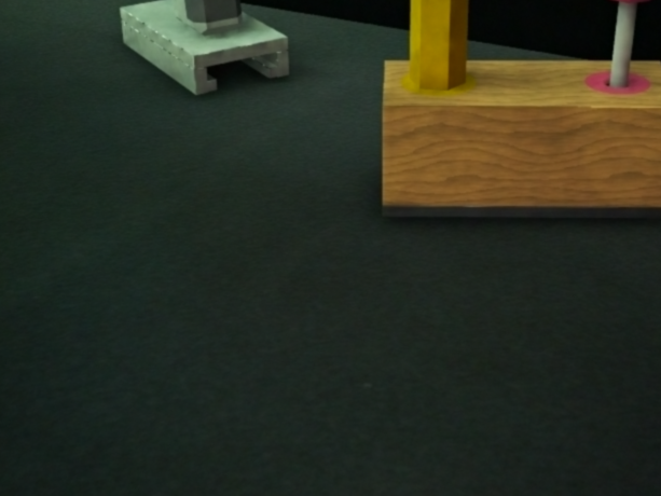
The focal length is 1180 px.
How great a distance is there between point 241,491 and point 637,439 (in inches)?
4.64

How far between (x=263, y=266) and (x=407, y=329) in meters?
0.069

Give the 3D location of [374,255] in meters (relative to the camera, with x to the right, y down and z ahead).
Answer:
(0.017, 0.003, 0.449)

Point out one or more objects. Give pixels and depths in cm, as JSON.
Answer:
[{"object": "tool block", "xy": [462, 168], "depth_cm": 46.4}, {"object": "screwdriver", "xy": [449, 13], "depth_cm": 45.1}, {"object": "drill", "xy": [160, 33], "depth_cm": 62.1}]

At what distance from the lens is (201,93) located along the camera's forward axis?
60.0 cm

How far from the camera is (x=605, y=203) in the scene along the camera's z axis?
46.7 centimetres

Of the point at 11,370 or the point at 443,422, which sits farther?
the point at 11,370

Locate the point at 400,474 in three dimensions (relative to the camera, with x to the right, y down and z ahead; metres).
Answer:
(0.020, 0.065, 0.335)

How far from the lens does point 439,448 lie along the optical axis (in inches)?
13.58

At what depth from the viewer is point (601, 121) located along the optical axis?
1.479 ft

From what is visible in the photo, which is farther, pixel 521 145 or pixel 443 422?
pixel 521 145

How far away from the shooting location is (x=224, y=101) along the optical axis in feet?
1.943

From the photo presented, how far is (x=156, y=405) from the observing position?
36.7 centimetres

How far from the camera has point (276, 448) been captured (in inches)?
13.66

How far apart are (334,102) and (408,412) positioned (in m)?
0.260

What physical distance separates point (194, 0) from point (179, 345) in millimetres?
264

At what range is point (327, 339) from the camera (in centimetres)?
39.8

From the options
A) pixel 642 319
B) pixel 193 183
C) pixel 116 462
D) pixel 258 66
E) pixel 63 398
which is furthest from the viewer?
pixel 258 66
